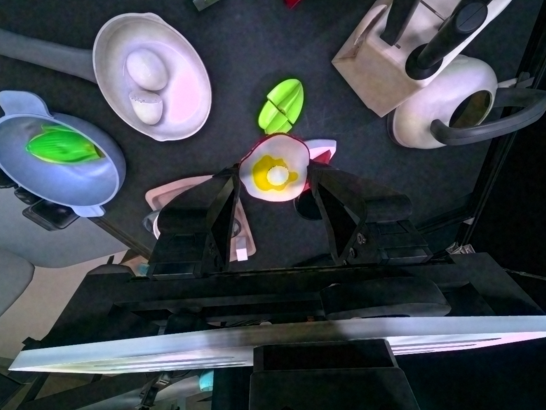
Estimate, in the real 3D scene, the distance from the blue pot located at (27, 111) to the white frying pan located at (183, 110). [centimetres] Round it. 15 centimetres
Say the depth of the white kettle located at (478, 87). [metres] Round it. 0.23 metres
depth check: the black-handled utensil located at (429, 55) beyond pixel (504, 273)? Yep
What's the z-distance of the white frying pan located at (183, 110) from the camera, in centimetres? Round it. 24 centimetres
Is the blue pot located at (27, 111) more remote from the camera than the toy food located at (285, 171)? Yep
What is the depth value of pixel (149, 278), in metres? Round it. 0.07 metres
